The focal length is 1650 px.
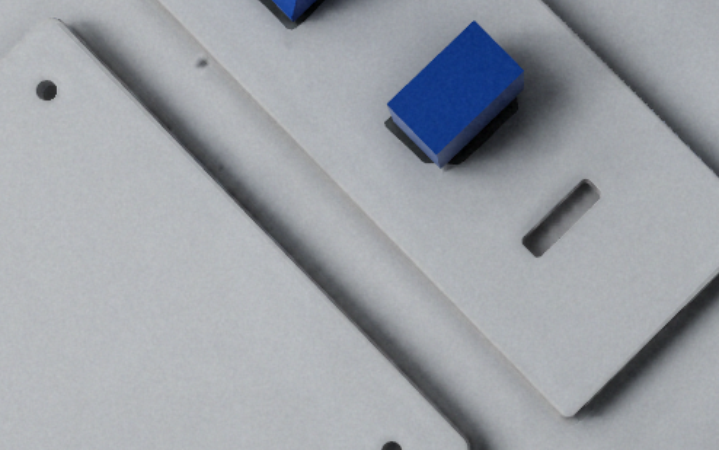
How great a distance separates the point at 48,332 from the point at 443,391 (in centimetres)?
7.1

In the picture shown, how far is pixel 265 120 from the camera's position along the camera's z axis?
12.13 inches

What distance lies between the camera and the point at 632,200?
0.957 ft

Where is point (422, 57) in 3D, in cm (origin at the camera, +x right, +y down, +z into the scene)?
(1.1, -3.0, 29.9)

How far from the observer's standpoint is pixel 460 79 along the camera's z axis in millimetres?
281

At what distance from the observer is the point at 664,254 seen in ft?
0.952

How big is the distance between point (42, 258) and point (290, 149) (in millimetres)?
48

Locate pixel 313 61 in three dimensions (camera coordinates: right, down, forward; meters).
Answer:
(-0.008, -0.029, 0.300)

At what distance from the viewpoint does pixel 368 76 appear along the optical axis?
0.299 metres

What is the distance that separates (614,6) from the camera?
0.999 ft

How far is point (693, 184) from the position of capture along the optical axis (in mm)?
291

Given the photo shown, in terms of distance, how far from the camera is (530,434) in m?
0.297

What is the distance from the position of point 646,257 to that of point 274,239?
0.067 m

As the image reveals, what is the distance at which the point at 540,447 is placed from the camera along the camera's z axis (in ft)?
0.972

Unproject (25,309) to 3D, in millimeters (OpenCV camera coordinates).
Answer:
(-59, 15, 300)

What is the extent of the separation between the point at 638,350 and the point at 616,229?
0.022 m
